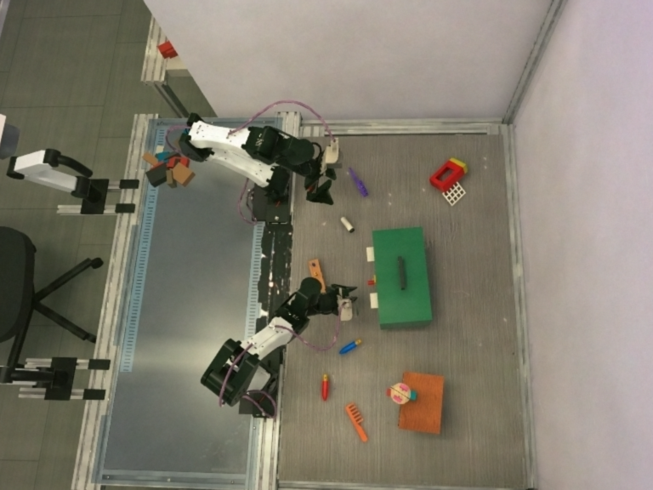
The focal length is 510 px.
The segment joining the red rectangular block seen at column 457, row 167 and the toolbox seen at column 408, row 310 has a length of 0.52 meters.
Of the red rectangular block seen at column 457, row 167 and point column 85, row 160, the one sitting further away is point column 85, row 160.
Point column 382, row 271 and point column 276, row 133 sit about 0.49 meters from each other.
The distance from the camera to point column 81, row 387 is 2.41 meters.
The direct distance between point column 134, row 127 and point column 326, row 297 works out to 1.01 meters.
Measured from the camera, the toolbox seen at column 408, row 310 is 1.43 meters away.
